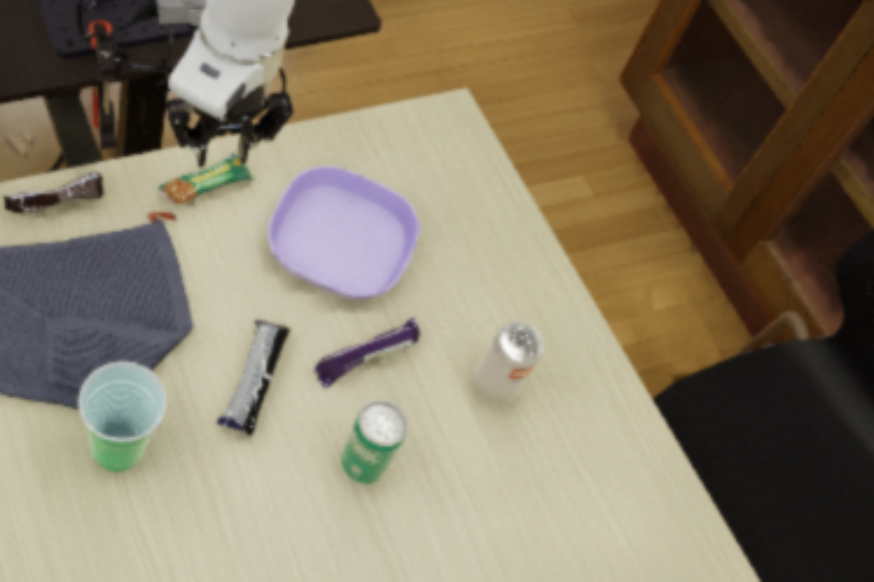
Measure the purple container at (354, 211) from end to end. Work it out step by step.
Real span ≈ 18.2 cm
Opposite edges: (279, 201), (406, 264)
Span in the image = √((406 − 279)² + (264 − 201)²) = 142 px
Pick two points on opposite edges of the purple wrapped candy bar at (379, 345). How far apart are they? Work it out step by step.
Real span ≈ 14.0 cm
Opposite edges: (317, 376), (418, 327)
Span in the image = √((418 − 317)² + (376 − 327)²) = 112 px
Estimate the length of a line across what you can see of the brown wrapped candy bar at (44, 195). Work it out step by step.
Real span ≈ 12.4 cm
Opposite edges: (4, 204), (102, 183)
Span in the image = √((102 − 4)² + (204 − 183)²) = 100 px
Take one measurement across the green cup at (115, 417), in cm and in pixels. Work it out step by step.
Real span ≈ 8.8 cm
Opposite edges: (82, 417), (162, 417)
Span in the image = 162 − 82 = 80 px
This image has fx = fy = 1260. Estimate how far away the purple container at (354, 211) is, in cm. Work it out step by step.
Depth = focal length × real span ÷ span in the image = 1260 × 18.2 ÷ 142 = 161.5 cm
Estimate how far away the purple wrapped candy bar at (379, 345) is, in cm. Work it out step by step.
Depth = focal length × real span ÷ span in the image = 1260 × 14.0 ÷ 112 = 157.5 cm
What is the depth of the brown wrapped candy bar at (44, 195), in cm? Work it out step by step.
Depth = focal length × real span ÷ span in the image = 1260 × 12.4 ÷ 100 = 156.2 cm
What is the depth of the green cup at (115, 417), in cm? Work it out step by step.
Depth = focal length × real span ÷ span in the image = 1260 × 8.8 ÷ 80 = 138.6 cm
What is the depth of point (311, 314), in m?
1.558
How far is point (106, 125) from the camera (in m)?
1.652
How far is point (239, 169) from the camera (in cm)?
165.3
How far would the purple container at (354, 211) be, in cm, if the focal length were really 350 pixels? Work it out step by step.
Depth = focal length × real span ÷ span in the image = 350 × 18.2 ÷ 142 = 44.9 cm
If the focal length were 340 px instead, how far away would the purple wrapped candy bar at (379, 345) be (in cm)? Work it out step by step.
Depth = focal length × real span ÷ span in the image = 340 × 14.0 ÷ 112 = 42.5 cm
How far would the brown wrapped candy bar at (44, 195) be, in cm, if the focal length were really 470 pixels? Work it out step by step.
Depth = focal length × real span ÷ span in the image = 470 × 12.4 ÷ 100 = 58.3 cm
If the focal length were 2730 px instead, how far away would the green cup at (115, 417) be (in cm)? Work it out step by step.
Depth = focal length × real span ÷ span in the image = 2730 × 8.8 ÷ 80 = 300.3 cm
